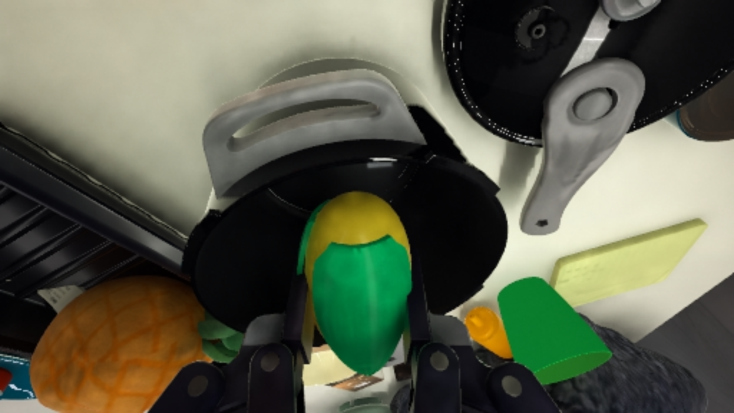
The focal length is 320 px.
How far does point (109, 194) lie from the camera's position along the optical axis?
0.547 ft

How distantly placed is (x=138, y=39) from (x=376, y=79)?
0.112m

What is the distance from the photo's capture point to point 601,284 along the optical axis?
13.51 inches

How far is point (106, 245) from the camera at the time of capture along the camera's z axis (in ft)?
0.627

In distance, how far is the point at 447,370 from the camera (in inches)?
3.48

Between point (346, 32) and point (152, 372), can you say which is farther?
point (152, 372)

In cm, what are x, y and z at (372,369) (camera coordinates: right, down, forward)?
(0.2, 5.9, 11.7)

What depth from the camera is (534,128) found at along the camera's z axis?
0.520 feet

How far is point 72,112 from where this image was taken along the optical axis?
140mm

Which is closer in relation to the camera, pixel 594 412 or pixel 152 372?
pixel 152 372

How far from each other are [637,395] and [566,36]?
0.398m

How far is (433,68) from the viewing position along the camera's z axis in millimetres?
154

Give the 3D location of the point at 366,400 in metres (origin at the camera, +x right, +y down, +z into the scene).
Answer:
(-0.001, 0.307, 0.510)

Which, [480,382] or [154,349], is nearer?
[480,382]

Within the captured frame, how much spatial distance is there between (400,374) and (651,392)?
277 mm

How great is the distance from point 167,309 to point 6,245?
94 millimetres

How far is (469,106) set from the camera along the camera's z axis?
0.507ft
